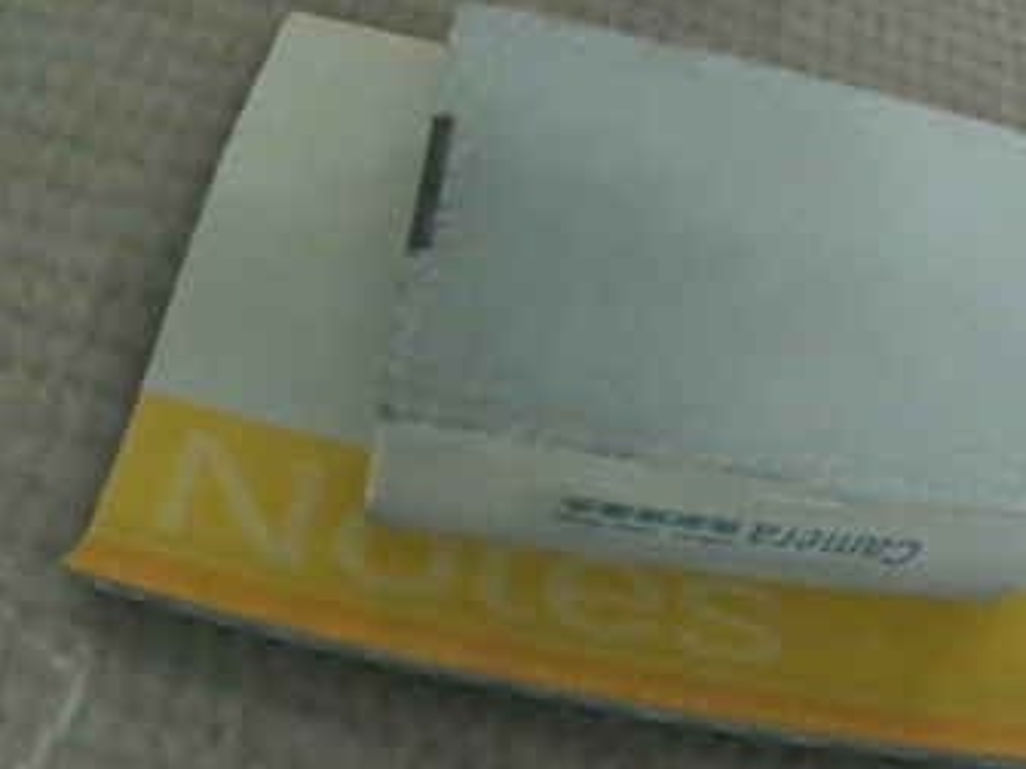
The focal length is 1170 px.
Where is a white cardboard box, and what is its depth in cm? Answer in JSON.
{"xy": [687, 209], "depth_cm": 20.8}
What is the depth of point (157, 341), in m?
0.215
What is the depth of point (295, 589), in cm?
19.4
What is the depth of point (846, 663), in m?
0.212
